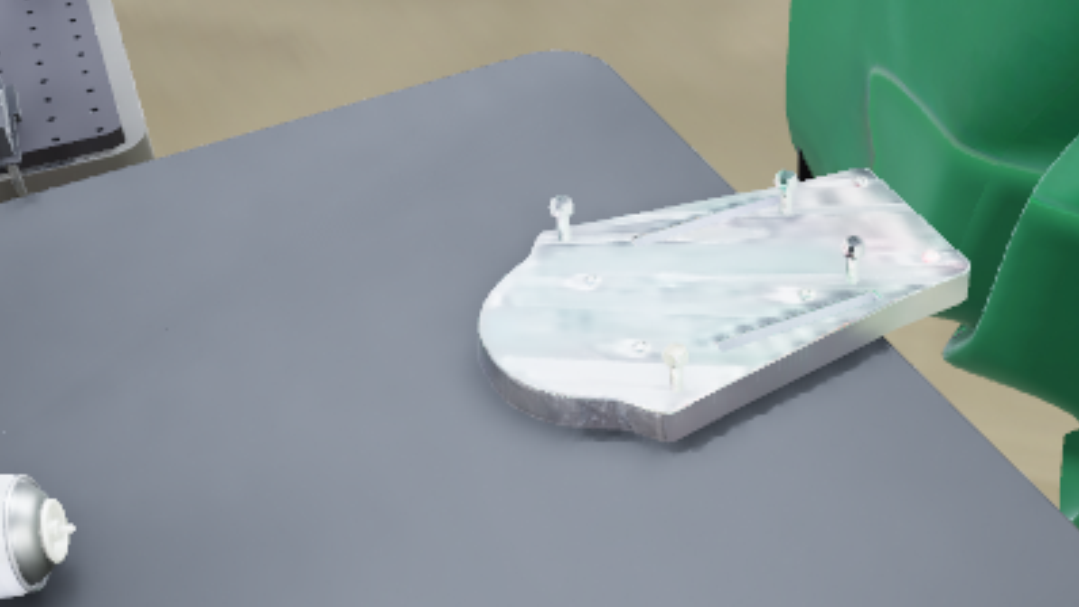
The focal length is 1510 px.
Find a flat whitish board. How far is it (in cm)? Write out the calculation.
Location: (741, 288)
Endpoints: (480, 333), (967, 279)
Size in pixels = sqrt((967 - 480)**2 + (333 - 279)**2) = 490 px
Physical size ~ 27.8 cm
Depth = focal length * physical size / size in pixels = 1510 * 27.8 / 490 = 85.7 cm
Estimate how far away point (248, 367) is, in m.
0.870
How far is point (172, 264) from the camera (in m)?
0.949
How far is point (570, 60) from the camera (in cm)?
110.8
